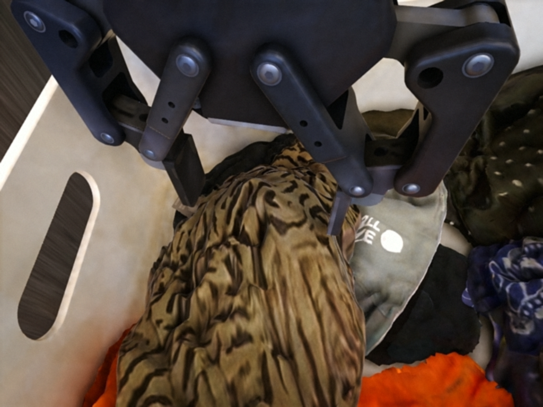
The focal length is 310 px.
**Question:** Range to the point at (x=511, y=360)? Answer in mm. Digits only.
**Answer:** 200

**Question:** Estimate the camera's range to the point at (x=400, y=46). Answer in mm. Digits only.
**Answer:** 83

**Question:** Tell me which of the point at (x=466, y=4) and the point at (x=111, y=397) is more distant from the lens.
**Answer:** point at (x=111, y=397)

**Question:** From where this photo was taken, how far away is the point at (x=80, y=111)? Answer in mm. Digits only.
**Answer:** 123

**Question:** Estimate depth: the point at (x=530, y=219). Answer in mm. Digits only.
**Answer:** 223

